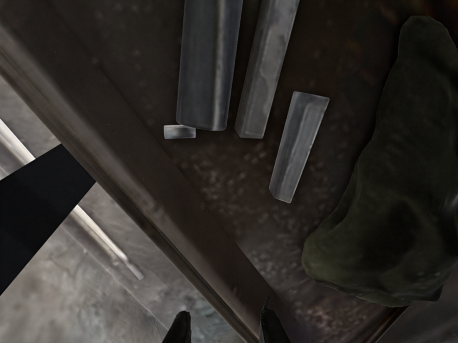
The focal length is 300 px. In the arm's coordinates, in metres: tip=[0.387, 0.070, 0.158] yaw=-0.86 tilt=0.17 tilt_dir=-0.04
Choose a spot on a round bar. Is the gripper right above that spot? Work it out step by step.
Round bar: at (203, 17)
Going straight down, the gripper lands at: (215, 213)
Error right in the picture ≈ -0.004 m
Error up in the picture ≈ 0.092 m
Picture right, in the arm's axes = (cos(yaw), sin(yaw)) = (cos(-0.86), sin(-0.86)) = (0.652, -0.758)
Picture up, in the arm's axes = (-sin(yaw), cos(yaw)) = (0.758, 0.652)
Move = error right * picture right + error up * picture up = -0.004 * (0.652, -0.758) + 0.092 * (0.758, 0.652) = (0.067, 0.063) m
Goal = tip + move = (0.387, 0.070) + (0.067, 0.063) = (0.454, 0.133) m
Distance to move = sqrt(0.067^2 + 0.063^2) = 0.092 m
Lined up (within 0.02 m)? 0.092 >= 0.02, so no
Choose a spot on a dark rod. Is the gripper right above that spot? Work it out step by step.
Dark rod: at (390, 316)
Going straight down, the gripper lands at: (215, 213)
Error right in the picture ≈ 0.113 m
Error up in the picture ≈ -0.076 m
Picture right, in the arm's axes = (cos(yaw), sin(yaw)) = (cos(-0.86), sin(-0.86)) = (0.652, -0.758)
Picture up, in the arm's axes = (-sin(yaw), cos(yaw)) = (0.758, 0.652)
Move = error right * picture right + error up * picture up = 0.113 * (0.652, -0.758) + (-0.076) * (0.758, 0.652) = (0.016, -0.135) m
Goal = tip + move = (0.387, 0.070) + (0.016, -0.135) = (0.403, -0.065) m
Distance to move = sqrt(0.016^2 + (-0.135)^2) = 0.136 m
Lined up (within 0.02 m)? 0.136 >= 0.02, so no
